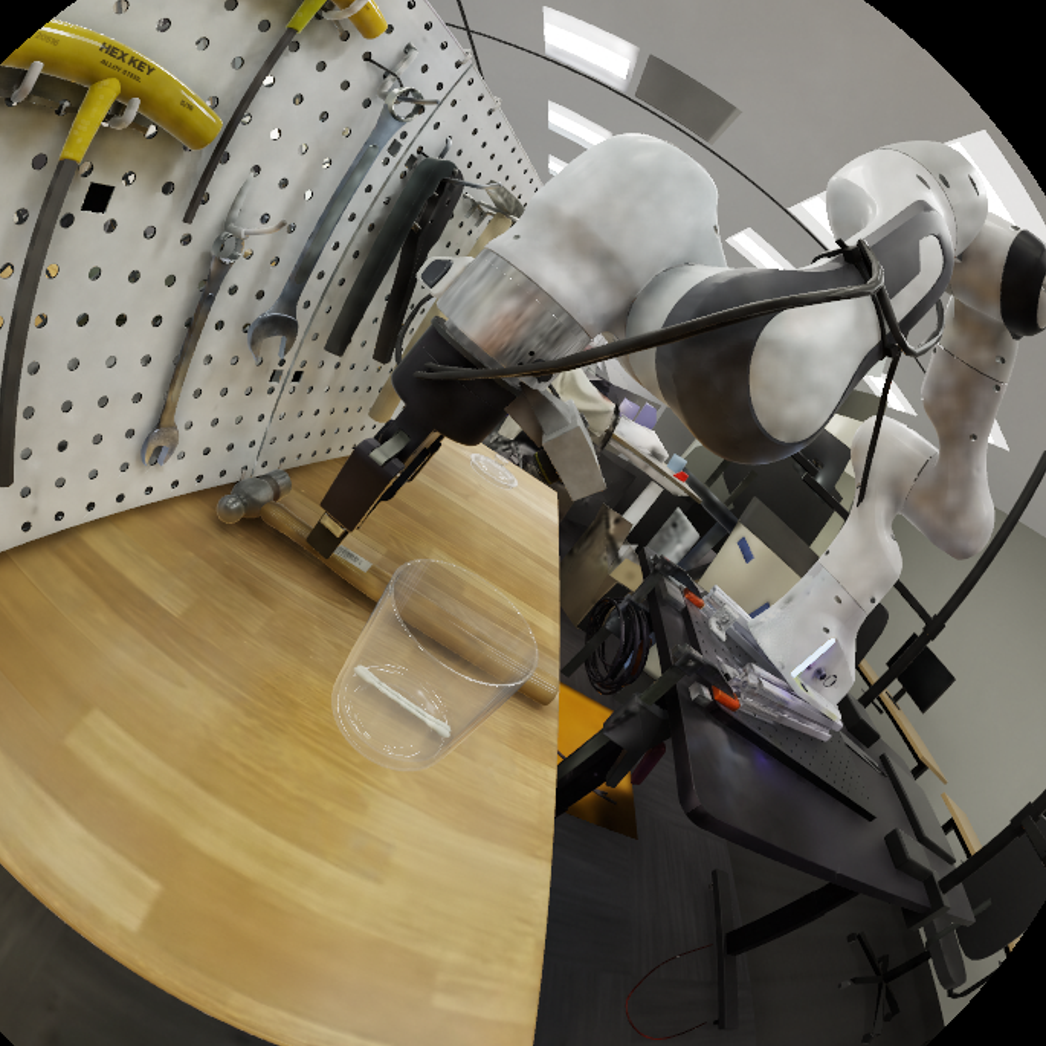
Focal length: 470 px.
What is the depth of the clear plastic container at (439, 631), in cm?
27.4
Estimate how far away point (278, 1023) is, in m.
0.10
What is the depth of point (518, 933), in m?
0.19
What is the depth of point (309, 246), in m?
0.23
